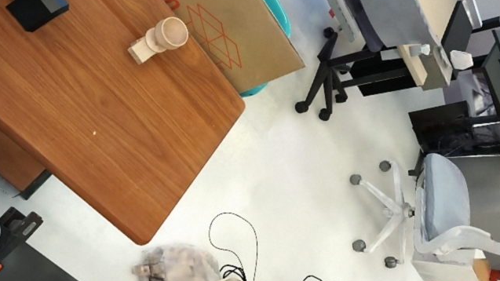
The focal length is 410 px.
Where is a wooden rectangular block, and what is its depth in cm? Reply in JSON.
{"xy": [141, 56], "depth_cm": 65.4}
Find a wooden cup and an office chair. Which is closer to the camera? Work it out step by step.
Wooden cup: at (169, 33), depth ≈ 66.3 cm
Office chair: at (428, 223), depth ≈ 204.1 cm
Depths: 66.3 < 204.1
Closer to the camera: wooden cup
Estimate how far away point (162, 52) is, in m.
0.752
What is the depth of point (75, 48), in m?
0.641
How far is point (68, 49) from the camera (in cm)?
63.3
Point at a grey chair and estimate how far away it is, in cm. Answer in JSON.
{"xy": [395, 12], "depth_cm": 162.5}
